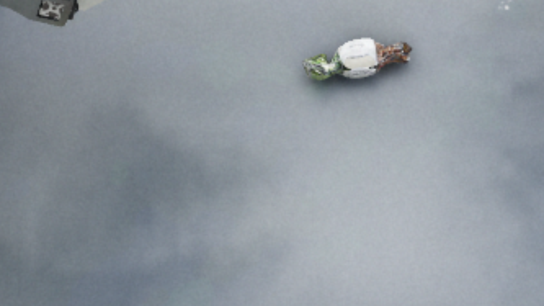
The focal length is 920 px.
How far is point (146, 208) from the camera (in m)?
0.481
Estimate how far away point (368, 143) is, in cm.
51.1
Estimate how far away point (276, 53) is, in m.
0.543
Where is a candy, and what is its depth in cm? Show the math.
Pixel: (355, 51)
Endpoints: (307, 76), (406, 42)
Apparent span = √((406 − 307)² + (76 − 42)²) = 105 px
Real span ≈ 6.1 cm
Distance = focal length × real span / apparent span = 920 × 6.1 / 105 = 53.4 cm
